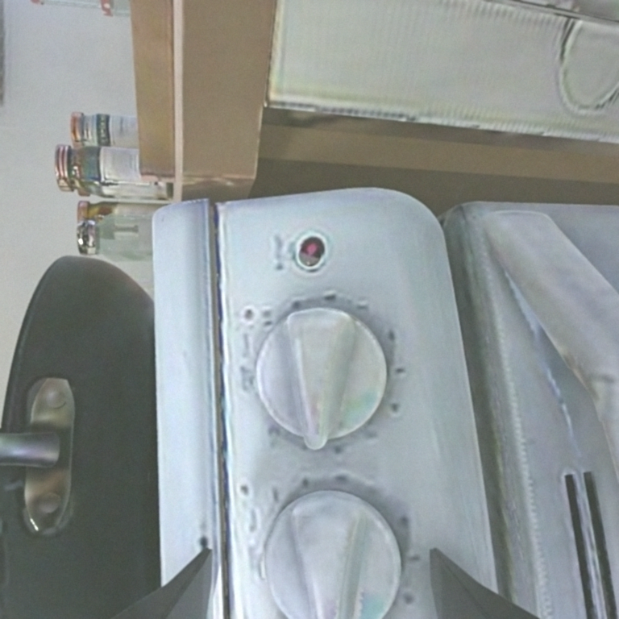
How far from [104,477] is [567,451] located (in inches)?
8.03

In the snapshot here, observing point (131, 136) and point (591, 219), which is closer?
point (591, 219)

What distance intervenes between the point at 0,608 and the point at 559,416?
243 mm

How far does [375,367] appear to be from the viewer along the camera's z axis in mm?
175

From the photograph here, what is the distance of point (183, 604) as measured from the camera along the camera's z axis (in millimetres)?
127

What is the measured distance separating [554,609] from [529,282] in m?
0.13

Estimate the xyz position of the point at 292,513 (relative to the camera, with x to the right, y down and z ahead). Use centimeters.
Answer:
(-0.6, 7.5, 17.3)

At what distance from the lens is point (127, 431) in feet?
0.77

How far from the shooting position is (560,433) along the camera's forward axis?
0.645 ft

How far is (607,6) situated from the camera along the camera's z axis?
18.8 cm

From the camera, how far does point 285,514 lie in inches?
6.88

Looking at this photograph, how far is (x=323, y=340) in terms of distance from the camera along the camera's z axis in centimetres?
16.1

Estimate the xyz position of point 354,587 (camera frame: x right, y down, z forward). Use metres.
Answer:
(0.016, 0.098, 0.166)

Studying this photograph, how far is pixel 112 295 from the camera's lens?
27.5 cm

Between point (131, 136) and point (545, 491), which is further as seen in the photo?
point (131, 136)

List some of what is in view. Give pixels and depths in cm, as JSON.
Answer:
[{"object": "spice jar", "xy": [105, 175], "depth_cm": 46.6}]

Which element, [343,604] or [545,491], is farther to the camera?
[545,491]

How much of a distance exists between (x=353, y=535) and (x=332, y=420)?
3.9 centimetres
